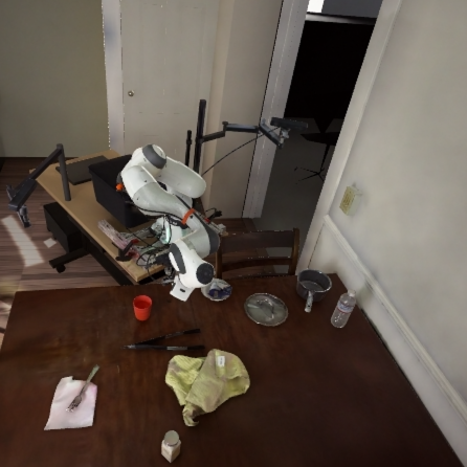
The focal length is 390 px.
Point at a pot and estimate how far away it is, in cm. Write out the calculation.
Position in the image: (316, 282)
Edges: (297, 274), (322, 299)
Apparent span = √((322 - 297)² + (299 - 274)²) = 35 px
Physical span ≈ 15.5 cm
Distance from the camera = focal length · physical span / apparent span = 390 · 15.5 / 35 = 172.7 cm
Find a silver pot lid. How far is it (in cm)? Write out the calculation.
Position in the image: (262, 303)
Edges: (251, 295), (280, 323)
Apparent span = √((280 - 251)² + (323 - 295)²) = 40 px
Physical span ≈ 18.6 cm
Distance from the camera = focal length · physical span / apparent span = 390 · 18.6 / 40 = 181.4 cm
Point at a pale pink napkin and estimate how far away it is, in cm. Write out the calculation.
Position in the image: (78, 416)
Edges: (52, 401), (94, 413)
Apparent span = √((94 - 52)² + (413 - 401)²) = 44 px
Physical span ≈ 15.1 cm
Distance from the camera = focal length · physical span / apparent span = 390 · 15.1 / 44 = 133.8 cm
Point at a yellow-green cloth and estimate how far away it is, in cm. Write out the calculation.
Position in the image: (205, 393)
Edges: (176, 395), (241, 362)
Apparent span = √((241 - 176)² + (395 - 362)²) = 73 px
Physical span ≈ 27.0 cm
Distance from the camera = focal length · physical span / apparent span = 390 · 27.0 / 73 = 144.2 cm
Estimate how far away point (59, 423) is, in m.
1.270
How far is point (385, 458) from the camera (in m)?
1.270
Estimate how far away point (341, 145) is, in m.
1.893
